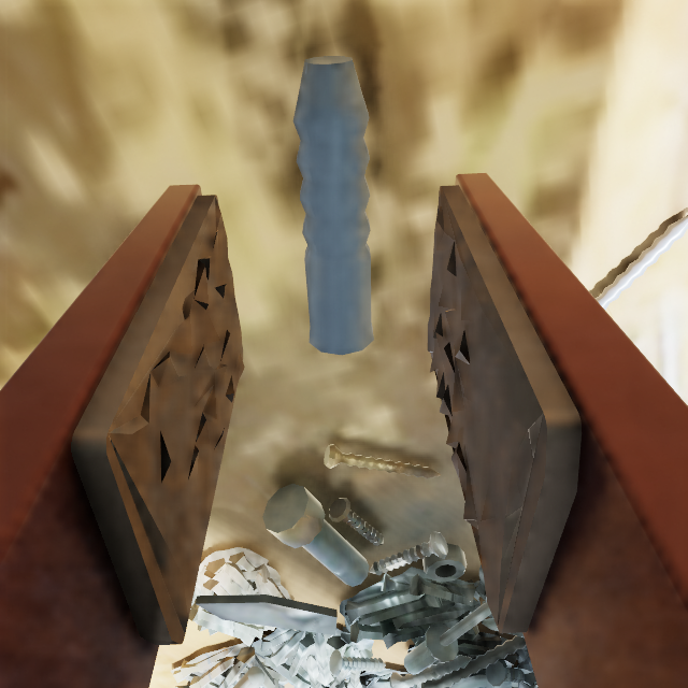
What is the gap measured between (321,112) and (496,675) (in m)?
0.146

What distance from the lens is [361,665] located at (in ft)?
0.489

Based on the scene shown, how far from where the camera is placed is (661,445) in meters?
0.029

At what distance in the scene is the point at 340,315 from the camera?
0.084 meters

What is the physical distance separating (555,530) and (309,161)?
5.3cm

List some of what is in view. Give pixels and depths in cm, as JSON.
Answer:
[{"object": "blind rivet", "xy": [443, 638], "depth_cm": 13.7}, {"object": "flat metal strip", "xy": [241, 607], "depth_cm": 13.4}, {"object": "ribbed wall plug", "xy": [323, 145], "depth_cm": 7.1}, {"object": "short thick bolt", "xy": [311, 531], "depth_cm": 11.4}]

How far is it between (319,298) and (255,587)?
0.279 feet

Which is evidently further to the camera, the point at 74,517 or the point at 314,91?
the point at 314,91

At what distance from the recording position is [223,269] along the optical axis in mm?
63

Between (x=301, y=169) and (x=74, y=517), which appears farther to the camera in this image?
(x=301, y=169)

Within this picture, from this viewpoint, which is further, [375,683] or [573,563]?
[375,683]

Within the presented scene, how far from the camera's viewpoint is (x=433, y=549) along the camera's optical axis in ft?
0.412

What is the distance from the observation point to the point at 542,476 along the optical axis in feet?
0.108

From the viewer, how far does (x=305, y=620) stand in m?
0.138

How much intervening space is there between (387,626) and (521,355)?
0.420 ft

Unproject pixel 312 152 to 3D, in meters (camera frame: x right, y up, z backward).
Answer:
(-0.004, 0.024, -0.072)

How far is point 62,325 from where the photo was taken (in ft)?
0.133

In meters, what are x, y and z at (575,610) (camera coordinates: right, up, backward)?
(0.014, -0.016, -0.034)
